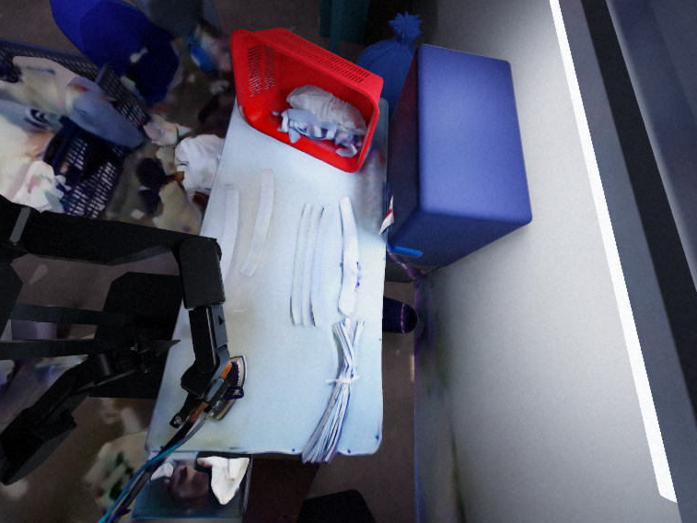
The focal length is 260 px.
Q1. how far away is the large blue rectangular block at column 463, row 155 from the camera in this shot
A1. 32.3 inches

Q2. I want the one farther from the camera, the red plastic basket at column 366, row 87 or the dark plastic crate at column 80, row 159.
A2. the dark plastic crate

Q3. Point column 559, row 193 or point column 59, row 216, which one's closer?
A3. point column 59, row 216

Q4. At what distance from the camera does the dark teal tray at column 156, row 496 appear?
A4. 30.7 inches

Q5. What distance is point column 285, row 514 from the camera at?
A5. 46.7 inches

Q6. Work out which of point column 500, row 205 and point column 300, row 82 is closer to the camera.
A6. point column 500, row 205

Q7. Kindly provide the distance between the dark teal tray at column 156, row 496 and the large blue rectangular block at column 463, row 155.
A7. 54.9 inches

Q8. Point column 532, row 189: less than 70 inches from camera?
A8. yes

